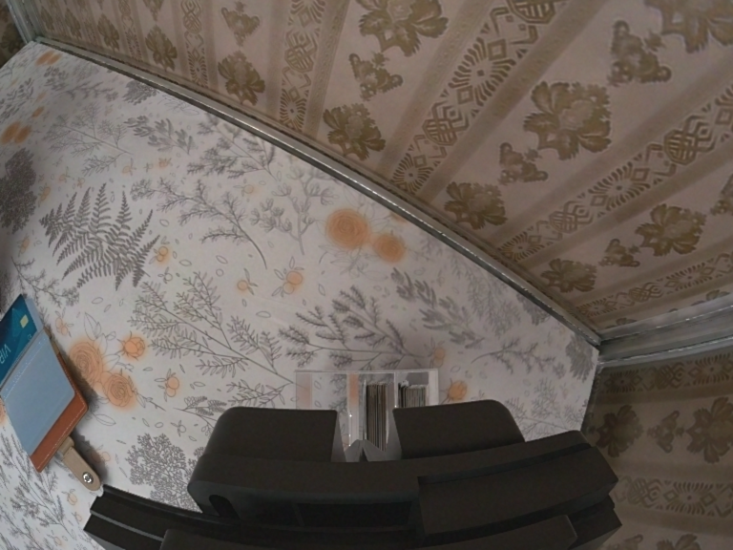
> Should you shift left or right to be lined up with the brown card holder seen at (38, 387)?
That's left.
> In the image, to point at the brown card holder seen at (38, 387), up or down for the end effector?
Down, toward the brown card holder seen at (38, 387).
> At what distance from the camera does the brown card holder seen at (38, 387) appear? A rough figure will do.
About 16 cm from the camera.
